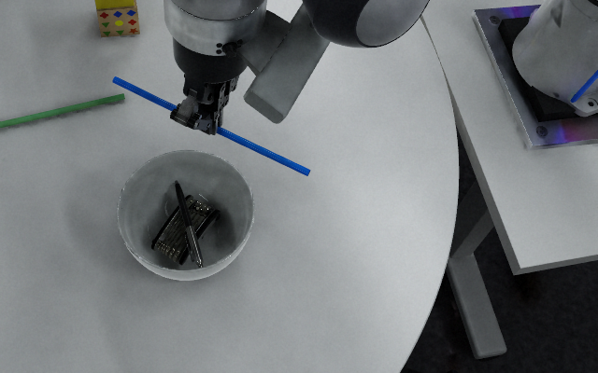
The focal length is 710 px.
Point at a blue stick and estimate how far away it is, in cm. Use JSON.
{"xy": [260, 149], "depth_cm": 78.8}
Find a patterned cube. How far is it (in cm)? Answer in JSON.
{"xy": [128, 15], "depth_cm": 96.9}
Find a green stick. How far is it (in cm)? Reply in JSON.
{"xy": [100, 101], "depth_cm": 93.6}
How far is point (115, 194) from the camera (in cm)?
88.2
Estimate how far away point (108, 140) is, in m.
0.918
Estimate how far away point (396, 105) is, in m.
0.995
